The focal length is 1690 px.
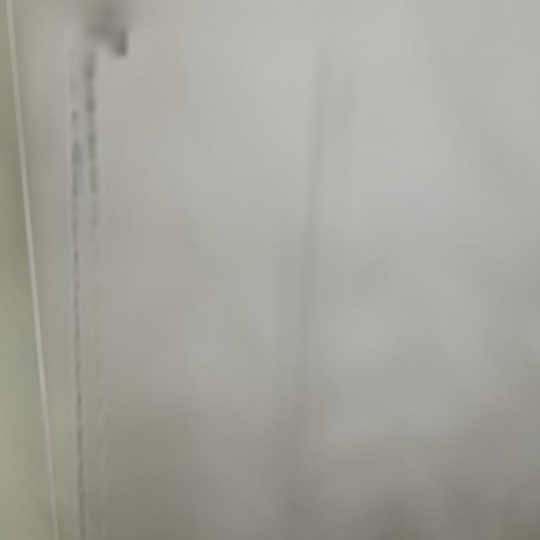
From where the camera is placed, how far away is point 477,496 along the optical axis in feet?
7.139

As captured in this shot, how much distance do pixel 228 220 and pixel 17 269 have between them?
0.261 metres

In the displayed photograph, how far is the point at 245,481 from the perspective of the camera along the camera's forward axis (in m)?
2.176

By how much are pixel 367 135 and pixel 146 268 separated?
0.314m

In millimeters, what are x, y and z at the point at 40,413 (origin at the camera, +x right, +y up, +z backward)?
(-288, -180, -2126)

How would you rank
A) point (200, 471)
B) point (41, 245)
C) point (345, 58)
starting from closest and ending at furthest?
point (345, 58), point (41, 245), point (200, 471)

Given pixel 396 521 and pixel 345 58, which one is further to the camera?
pixel 396 521

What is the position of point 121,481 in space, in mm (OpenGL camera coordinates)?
(-192, -273, -2183)

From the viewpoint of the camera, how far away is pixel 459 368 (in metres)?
2.065

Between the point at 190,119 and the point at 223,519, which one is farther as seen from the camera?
the point at 223,519

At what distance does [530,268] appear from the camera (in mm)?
1981

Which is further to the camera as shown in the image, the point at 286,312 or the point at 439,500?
the point at 439,500

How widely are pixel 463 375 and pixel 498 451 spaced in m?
0.129

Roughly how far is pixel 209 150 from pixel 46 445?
1.526ft

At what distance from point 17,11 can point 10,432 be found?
58.3 centimetres

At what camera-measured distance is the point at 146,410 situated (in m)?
2.117

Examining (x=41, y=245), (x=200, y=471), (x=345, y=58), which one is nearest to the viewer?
(x=345, y=58)

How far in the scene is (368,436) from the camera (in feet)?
6.980

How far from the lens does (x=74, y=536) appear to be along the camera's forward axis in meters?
2.238

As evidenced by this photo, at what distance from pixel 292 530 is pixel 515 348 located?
0.403 m

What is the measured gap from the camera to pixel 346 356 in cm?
206.0

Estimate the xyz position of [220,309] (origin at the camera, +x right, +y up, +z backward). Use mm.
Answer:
(-59, -48, -2029)

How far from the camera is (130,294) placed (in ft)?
6.633
